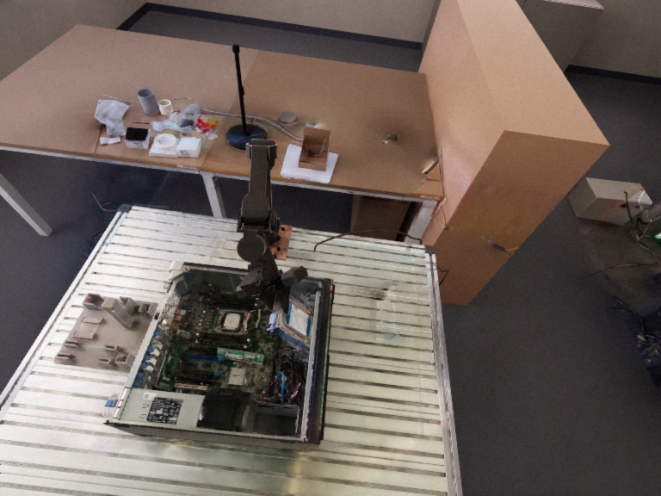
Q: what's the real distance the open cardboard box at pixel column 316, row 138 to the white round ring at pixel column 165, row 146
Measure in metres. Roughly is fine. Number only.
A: 0.7
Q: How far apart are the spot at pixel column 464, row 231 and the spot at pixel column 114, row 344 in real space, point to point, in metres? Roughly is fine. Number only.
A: 1.4
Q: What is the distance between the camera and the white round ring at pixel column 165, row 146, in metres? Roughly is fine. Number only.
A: 1.5
